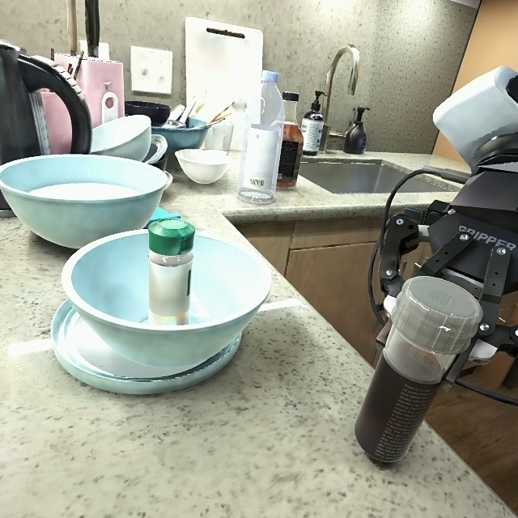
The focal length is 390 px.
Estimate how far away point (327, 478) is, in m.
0.279
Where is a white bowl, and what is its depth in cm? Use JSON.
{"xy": [189, 162], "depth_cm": 83.5}
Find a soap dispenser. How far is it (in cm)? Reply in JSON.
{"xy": [311, 144], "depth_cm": 134.9}
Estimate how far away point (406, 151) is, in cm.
174.5
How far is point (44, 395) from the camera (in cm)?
31.2
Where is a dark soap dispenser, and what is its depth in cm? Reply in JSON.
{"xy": [351, 143], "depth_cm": 150.5}
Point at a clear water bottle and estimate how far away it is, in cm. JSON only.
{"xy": [268, 129], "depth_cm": 74.8}
